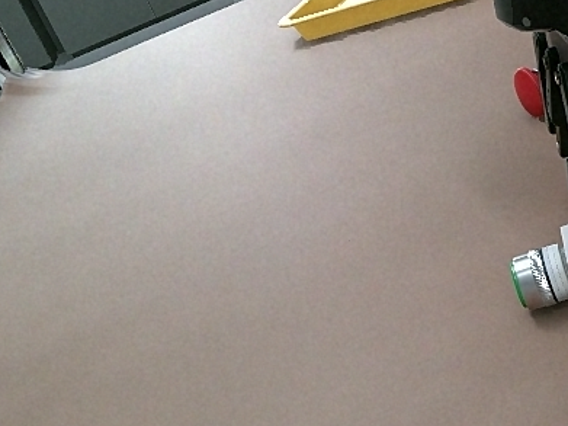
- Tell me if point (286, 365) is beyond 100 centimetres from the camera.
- no
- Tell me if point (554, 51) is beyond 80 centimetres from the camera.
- no
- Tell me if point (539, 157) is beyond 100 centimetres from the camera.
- no
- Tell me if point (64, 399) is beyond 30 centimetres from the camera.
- yes
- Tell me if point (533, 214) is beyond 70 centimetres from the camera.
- no
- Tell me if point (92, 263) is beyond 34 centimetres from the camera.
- yes
